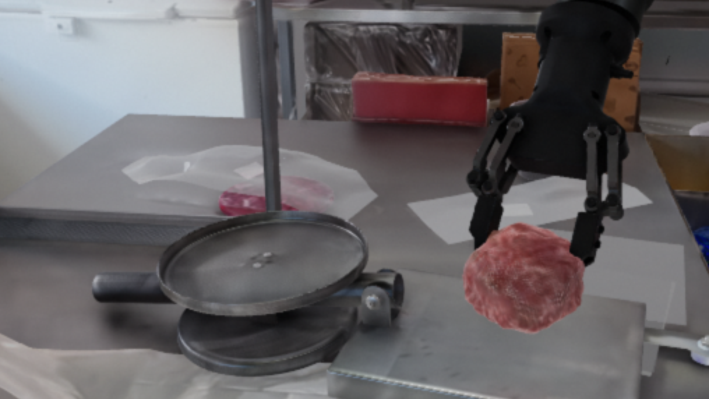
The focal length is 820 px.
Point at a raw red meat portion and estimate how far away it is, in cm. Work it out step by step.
Location: (521, 261)
Edge pixels: (477, 249), (576, 308)
Size in the image = sqrt((576 - 477)^2 + (308 - 249)^2) = 115 px
Physical size ≈ 7.1 cm
Depth = focal length * physical size / size in the image = 820 * 7.1 / 115 = 50.6 cm
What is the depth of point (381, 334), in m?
0.592
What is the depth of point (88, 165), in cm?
99.1
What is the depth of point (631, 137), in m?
1.106
